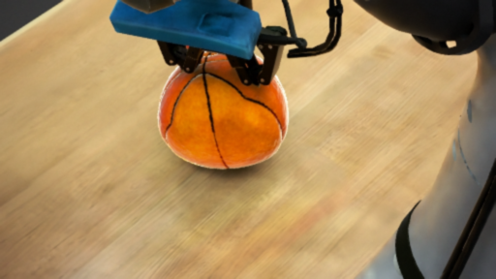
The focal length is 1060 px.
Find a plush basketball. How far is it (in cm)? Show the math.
Pixel: (233, 114)
Edges: (162, 92), (284, 138)
Size in the image = √((284 - 162)² + (138 - 92)²) = 130 px
Real size ≈ 13.5 cm
Depth = focal length × real size / size in the image = 1060 × 13.5 / 130 = 110.1 cm
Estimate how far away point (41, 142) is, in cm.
120.3
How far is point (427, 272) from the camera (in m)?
0.61
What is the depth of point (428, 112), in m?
1.20
